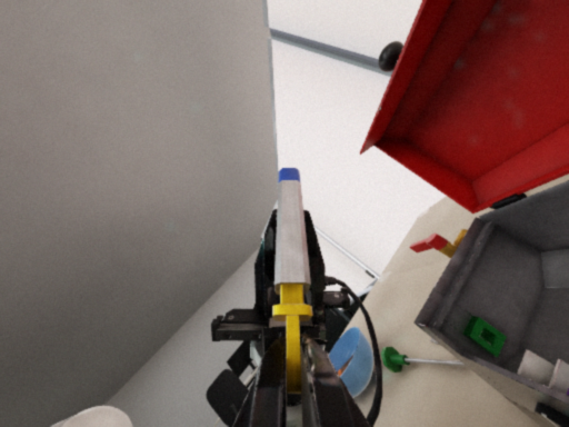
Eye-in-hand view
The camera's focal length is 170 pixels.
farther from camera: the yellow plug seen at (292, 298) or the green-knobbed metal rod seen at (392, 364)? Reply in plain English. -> The more distant is the green-knobbed metal rod.
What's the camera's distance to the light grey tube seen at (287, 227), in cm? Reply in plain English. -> The camera is 9.4 centimeters from the light grey tube seen at (287, 227).
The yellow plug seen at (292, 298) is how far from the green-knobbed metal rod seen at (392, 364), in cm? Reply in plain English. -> About 33.6 centimeters, straight-line.
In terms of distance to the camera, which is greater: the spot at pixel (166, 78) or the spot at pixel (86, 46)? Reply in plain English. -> Probably the spot at pixel (166, 78).
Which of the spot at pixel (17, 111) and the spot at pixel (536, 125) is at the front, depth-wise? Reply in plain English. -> That would be the spot at pixel (536, 125).
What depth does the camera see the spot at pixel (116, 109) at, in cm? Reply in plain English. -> Approximately 125.1 centimeters.
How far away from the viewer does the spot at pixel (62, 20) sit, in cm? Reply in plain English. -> It's about 90.7 centimeters away.
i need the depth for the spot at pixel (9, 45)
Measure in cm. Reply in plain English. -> It's 84.5 centimeters away.
